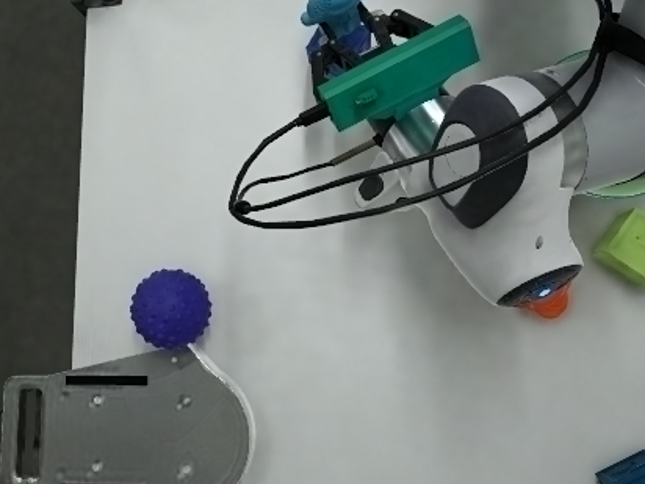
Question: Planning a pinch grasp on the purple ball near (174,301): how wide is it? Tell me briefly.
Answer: 0.084 metres wide.

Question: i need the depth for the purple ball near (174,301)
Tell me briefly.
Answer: The depth is 0.778 metres.

